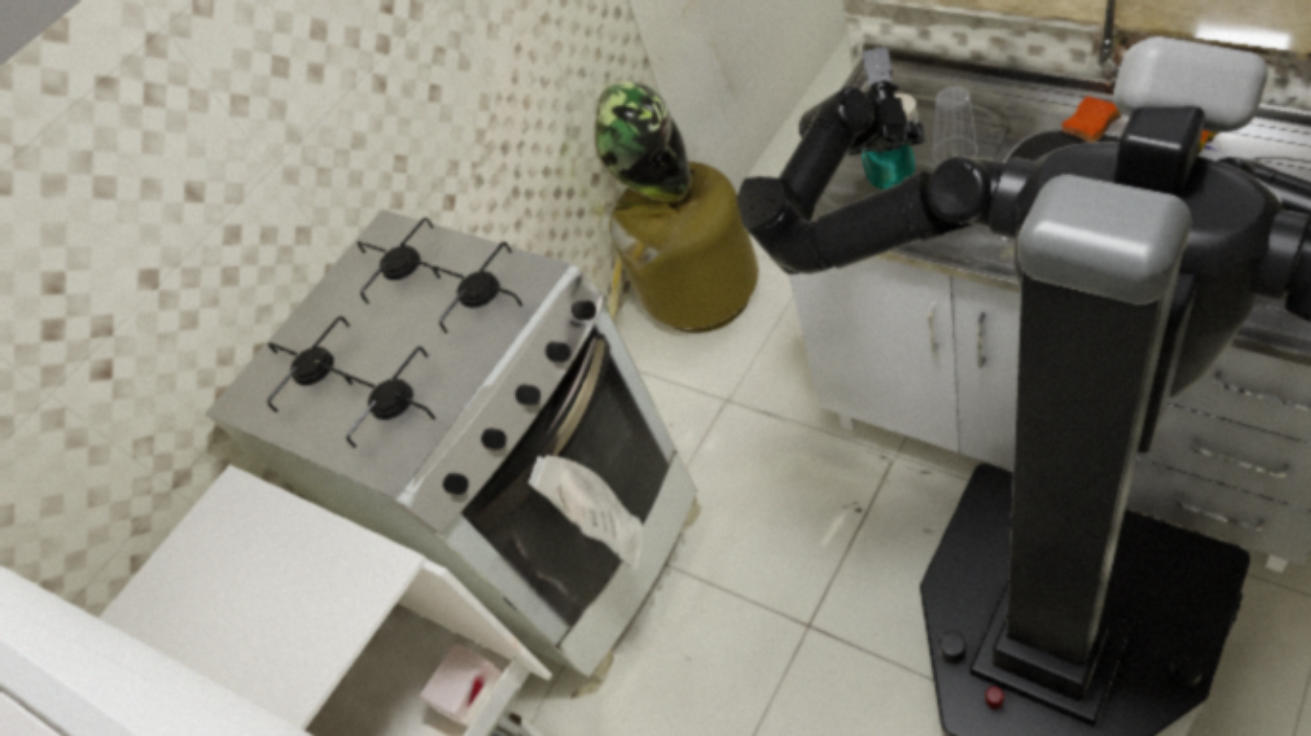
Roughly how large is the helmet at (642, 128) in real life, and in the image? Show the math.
Physical span: about 27.9 cm
Endpoints: (642, 82), (642, 193)
Apparent span = 193 - 82 = 111 px
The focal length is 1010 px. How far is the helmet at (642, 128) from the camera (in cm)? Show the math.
Distance = focal length * physical span / apparent span = 1010 * 27.9 / 111 = 253.9 cm
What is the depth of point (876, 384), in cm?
238.8
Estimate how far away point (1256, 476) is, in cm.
197.0
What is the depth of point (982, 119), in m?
2.099
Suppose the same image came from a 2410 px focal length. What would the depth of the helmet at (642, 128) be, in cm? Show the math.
Distance = focal length * physical span / apparent span = 2410 * 27.9 / 111 = 605.8 cm
